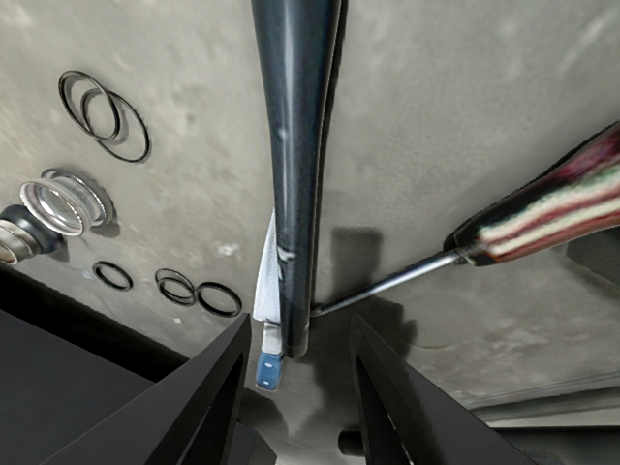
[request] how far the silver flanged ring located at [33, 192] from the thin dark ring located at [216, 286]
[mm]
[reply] approx. 133mm
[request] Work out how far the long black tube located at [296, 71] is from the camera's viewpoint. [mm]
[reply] approx. 81mm
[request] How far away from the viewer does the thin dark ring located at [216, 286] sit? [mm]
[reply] approx. 201mm
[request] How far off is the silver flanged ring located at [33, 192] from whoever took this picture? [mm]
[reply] approx. 162mm
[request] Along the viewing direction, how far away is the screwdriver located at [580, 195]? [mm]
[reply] approx. 87mm
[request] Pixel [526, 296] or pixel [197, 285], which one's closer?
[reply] pixel [526, 296]
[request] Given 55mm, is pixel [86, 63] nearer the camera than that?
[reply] no
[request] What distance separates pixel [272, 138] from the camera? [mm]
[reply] approx. 99mm
